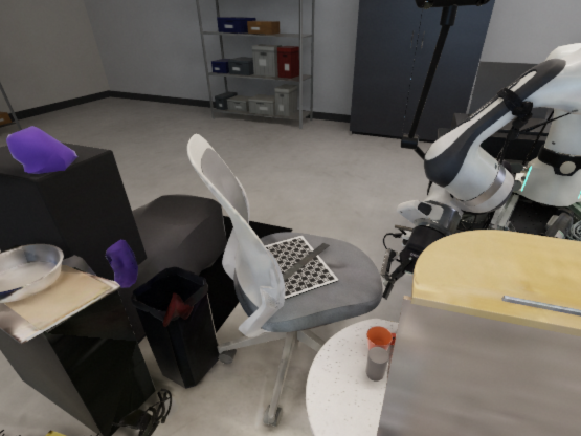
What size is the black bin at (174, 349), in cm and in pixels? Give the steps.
True size ≈ 44.5 cm
Opposite edges: (160, 271), (204, 376)
Size in pixels = √((204 - 160)² + (376 - 271)²) = 114 px
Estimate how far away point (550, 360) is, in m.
0.321
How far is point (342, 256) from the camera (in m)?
1.311
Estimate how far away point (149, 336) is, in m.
1.229
